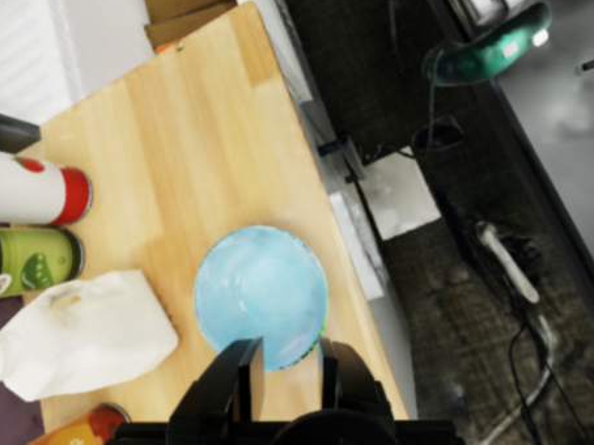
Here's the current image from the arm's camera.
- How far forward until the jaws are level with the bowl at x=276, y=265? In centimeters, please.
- approx. 5.3 centimeters
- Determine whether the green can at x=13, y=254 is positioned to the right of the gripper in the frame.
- no
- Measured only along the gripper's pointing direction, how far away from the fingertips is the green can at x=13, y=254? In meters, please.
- approx. 0.055 meters
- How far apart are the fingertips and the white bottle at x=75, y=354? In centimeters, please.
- approx. 10.1 centimeters
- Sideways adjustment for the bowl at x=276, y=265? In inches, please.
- left 0.5 inches
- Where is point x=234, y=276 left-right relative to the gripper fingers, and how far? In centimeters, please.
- left 3.6 centimeters
